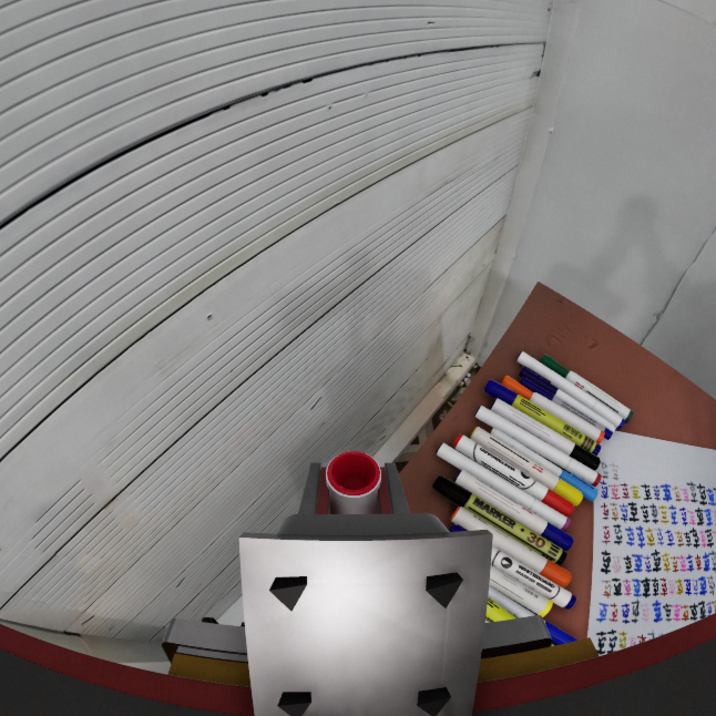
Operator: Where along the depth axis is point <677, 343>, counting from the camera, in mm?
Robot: 853 mm
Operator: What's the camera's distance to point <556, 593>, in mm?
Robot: 306 mm
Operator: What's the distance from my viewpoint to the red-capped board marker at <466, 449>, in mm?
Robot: 400 mm
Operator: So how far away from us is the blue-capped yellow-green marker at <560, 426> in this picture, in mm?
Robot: 413 mm
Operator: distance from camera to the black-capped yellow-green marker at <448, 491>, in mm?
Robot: 370 mm
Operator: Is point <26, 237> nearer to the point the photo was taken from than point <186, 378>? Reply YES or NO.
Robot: YES
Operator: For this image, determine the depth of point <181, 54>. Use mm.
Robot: 207 mm
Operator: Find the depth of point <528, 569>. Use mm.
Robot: 323 mm
